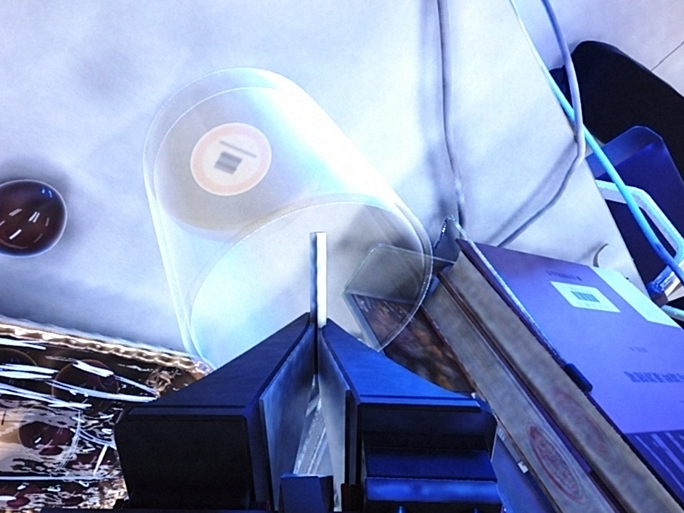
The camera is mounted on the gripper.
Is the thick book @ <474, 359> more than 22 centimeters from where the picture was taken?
yes

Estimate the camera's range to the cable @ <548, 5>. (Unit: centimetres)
30.8

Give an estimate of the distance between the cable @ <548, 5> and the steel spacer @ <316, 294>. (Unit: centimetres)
22.3

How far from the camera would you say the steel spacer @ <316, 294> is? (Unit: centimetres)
17.9

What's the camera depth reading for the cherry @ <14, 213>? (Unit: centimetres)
19.4

